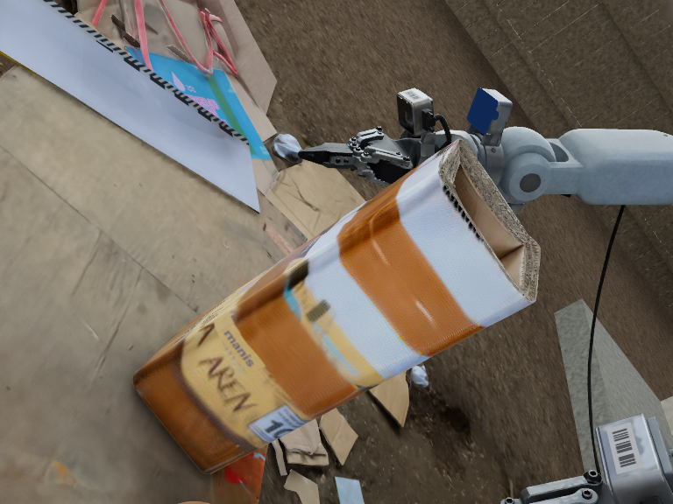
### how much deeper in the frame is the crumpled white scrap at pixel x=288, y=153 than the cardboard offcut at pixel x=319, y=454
1.7 feet

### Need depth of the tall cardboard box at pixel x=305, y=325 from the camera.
1.6 feet

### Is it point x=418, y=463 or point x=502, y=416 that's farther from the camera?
Point x=502, y=416

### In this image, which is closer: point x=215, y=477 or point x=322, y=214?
Point x=215, y=477

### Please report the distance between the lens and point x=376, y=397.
4.7 feet

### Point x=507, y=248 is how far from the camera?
1.7 feet

